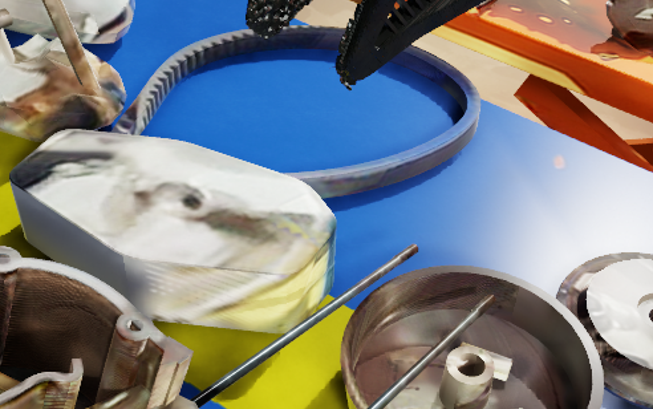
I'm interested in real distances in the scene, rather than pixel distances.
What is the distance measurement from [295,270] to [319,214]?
1.92 inches

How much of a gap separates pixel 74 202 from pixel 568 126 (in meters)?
1.097

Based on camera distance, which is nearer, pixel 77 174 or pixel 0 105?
pixel 77 174

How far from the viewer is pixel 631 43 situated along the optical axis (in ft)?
4.051

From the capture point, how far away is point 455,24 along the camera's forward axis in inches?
52.58

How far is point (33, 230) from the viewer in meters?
0.545

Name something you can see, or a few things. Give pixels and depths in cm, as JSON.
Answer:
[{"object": "toothed drive belt", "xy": [446, 142], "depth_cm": 62.6}]

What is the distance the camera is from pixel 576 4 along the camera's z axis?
1347 mm

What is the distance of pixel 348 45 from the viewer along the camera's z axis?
313 mm

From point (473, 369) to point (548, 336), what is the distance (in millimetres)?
56

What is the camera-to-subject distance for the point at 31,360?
15.45 inches

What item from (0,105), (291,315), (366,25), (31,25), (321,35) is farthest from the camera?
(321,35)

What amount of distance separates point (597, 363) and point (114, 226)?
28.1 cm

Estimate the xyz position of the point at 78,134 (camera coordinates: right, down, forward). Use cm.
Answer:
(-15.9, -4.5, 56.6)

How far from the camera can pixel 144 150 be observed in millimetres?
555

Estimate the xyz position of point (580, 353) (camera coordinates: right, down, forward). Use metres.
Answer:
(0.140, 0.082, 0.463)

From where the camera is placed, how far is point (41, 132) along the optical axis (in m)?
0.617

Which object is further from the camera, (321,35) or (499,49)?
(499,49)
